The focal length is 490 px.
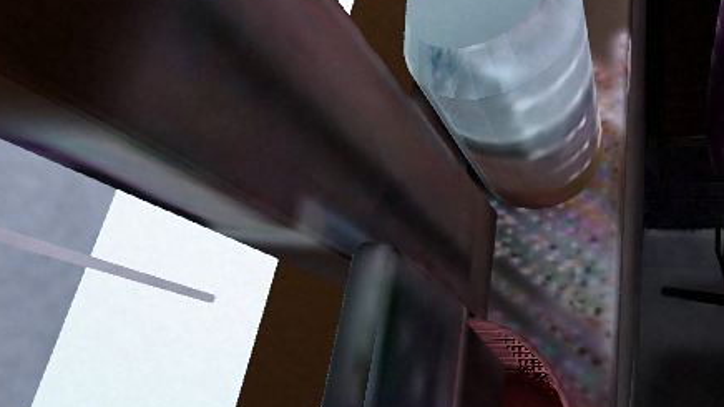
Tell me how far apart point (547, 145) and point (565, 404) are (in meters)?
0.121

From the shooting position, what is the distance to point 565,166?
25.3 cm

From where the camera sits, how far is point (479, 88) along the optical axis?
0.195 metres

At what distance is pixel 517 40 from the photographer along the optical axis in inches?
7.12

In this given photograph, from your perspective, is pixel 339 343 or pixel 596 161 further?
pixel 596 161

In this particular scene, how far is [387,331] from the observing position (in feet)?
0.419

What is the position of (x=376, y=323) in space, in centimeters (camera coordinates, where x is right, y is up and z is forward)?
(0.5, -3.0, 12.6)

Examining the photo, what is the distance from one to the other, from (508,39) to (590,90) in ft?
0.230

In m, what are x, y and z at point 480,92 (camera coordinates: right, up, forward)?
(0.050, 0.045, 0.195)

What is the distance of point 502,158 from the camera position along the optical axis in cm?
24.2

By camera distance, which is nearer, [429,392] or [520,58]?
[429,392]

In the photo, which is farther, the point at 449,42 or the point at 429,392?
the point at 449,42

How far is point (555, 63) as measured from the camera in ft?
0.618

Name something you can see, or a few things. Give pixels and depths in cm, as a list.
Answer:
- plastic bottle (515,98): 19.7 cm

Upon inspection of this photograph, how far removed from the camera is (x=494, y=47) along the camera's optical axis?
7.18 inches

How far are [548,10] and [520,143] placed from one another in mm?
65

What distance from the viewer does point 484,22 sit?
18.5 centimetres

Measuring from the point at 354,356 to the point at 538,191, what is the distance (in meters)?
0.186
